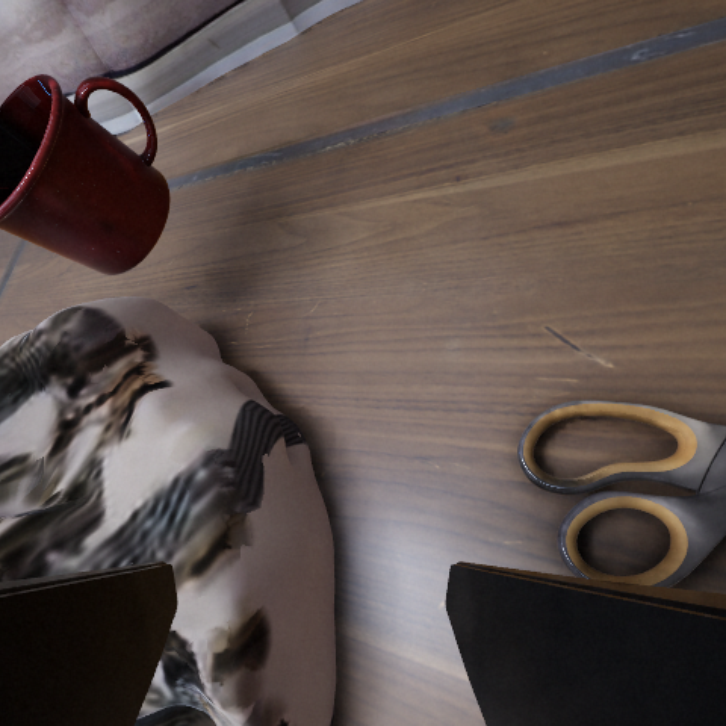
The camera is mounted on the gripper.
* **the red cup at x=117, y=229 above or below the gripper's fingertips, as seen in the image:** above
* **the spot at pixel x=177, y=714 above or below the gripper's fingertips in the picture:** below
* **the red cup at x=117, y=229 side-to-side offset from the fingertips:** 4.6 inches left
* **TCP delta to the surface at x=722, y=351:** 7.4 inches right, then 0.4 inches up, then 4.7 inches forward
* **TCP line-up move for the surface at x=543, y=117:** 6.0 inches right, then 5.0 inches up
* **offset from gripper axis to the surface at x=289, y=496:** 0.5 inches left, then 2.7 inches down
